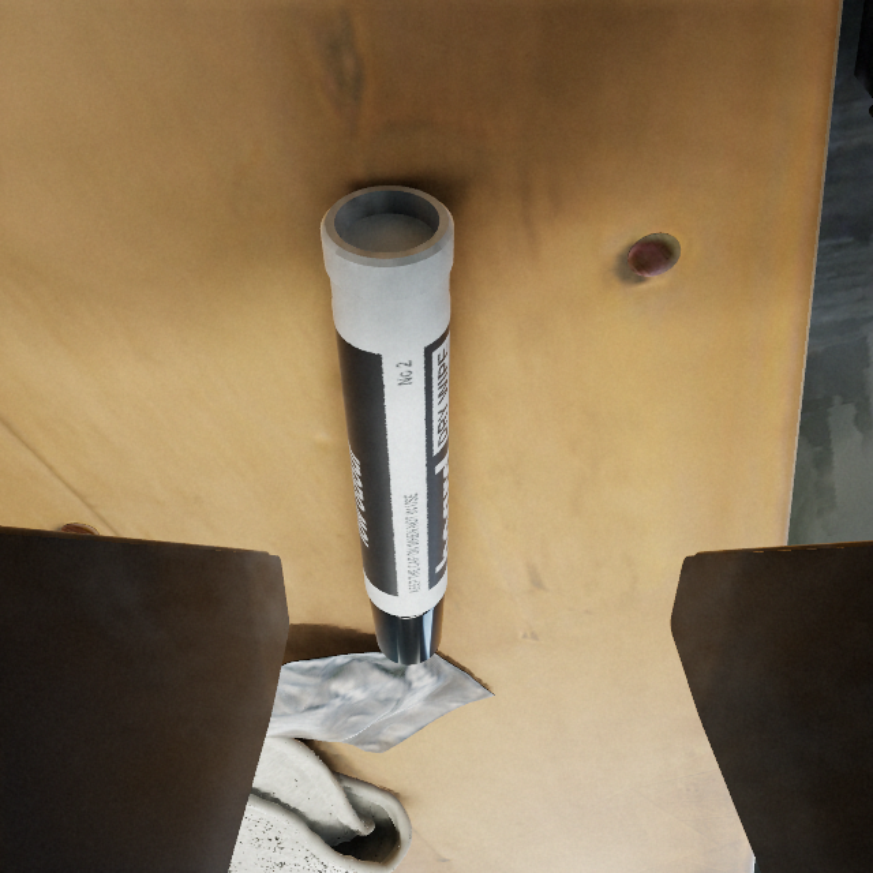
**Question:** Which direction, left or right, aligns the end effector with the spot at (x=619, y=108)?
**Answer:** Right

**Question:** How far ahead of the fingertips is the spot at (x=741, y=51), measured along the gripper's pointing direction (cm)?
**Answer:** 4.1 cm

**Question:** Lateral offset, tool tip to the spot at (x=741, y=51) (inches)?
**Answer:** Right: 1.3 in

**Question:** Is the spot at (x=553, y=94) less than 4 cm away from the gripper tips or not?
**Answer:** No

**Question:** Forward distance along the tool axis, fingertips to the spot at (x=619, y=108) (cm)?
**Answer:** 4.3 cm

